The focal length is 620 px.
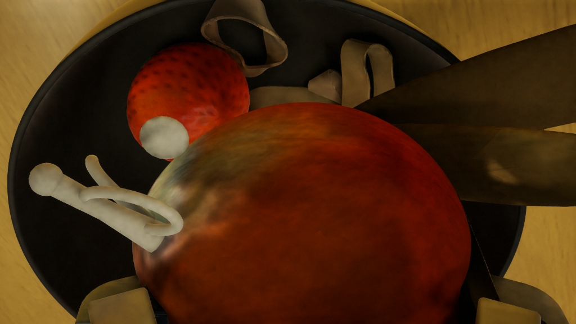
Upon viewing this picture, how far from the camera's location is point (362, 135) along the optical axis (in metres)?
0.121

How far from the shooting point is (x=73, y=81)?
21.2cm

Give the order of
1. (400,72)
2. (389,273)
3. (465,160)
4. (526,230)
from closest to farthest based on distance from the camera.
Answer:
(389,273), (465,160), (400,72), (526,230)

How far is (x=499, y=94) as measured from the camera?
14.7 centimetres

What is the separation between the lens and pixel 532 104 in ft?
0.482

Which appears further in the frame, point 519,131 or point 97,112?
point 97,112

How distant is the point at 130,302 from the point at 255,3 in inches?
5.34

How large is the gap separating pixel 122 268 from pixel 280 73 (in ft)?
0.341

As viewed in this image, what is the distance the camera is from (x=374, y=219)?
4.22 inches

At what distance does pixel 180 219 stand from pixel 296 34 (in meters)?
0.143

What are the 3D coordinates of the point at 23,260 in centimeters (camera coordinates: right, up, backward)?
(-13.2, -4.9, -30.9)

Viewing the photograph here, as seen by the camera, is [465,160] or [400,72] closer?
[465,160]

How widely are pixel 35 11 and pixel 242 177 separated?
0.161m

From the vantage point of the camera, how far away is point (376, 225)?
0.107 m

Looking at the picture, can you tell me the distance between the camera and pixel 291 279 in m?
0.104

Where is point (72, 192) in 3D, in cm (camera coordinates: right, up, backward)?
(-3.6, -0.5, -10.4)

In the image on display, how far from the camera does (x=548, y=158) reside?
12.0 cm
